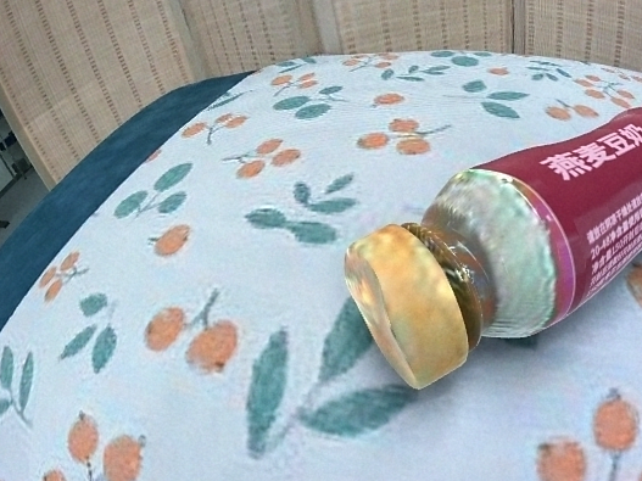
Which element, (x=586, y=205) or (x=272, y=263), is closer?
(x=586, y=205)

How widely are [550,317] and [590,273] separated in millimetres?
16

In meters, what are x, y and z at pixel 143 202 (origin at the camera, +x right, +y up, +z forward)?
(-0.132, 0.028, 0.227)

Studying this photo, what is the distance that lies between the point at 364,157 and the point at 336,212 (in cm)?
5.1

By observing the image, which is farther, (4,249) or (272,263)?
(4,249)

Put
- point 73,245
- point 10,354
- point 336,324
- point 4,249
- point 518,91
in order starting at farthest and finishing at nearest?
point 4,249 → point 518,91 → point 73,245 → point 10,354 → point 336,324

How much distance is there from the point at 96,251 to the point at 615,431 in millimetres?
283

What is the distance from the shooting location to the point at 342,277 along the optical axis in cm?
13.7

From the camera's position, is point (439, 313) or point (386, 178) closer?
point (439, 313)

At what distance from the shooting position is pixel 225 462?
0.09m

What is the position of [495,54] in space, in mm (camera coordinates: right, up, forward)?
(201, 217, 314)

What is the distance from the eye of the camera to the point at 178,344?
0.424 ft

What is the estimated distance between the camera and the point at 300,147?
223 millimetres

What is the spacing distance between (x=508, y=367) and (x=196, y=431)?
0.355ft

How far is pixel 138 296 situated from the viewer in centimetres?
15.5

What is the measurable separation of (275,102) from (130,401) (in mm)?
277

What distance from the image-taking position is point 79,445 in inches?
3.87

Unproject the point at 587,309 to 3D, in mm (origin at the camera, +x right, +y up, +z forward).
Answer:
(99, -26, 97)

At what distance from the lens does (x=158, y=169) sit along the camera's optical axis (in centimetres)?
26.0

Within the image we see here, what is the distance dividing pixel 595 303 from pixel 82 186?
42.0 centimetres

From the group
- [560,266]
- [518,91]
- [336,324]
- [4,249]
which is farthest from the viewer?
[4,249]

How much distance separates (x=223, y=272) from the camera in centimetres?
15.4

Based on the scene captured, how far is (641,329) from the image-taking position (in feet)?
0.27
